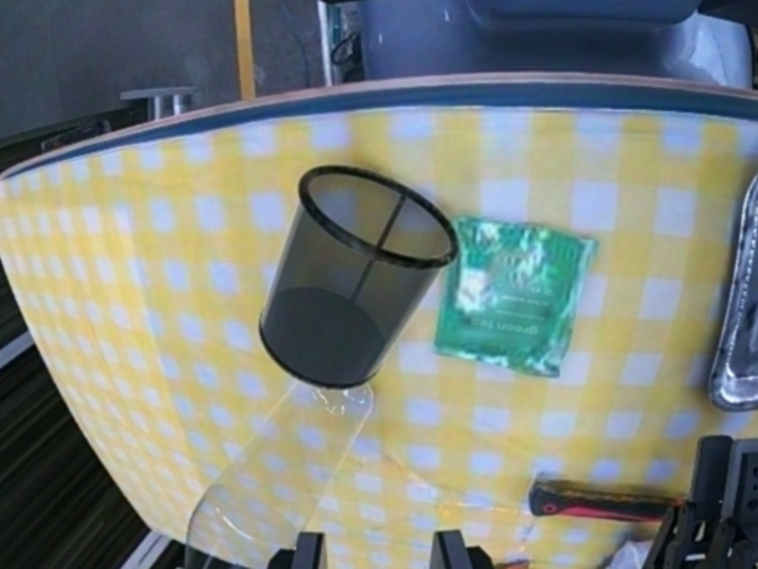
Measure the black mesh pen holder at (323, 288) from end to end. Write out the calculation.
Real span: about 12.6 cm
Opposite edges: (277, 364), (402, 183)
Apparent span = sqrt((402 - 277)^2 + (364 - 183)^2) = 220 px
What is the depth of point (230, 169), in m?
0.286
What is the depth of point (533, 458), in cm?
31.0
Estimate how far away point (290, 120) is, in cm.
25.7
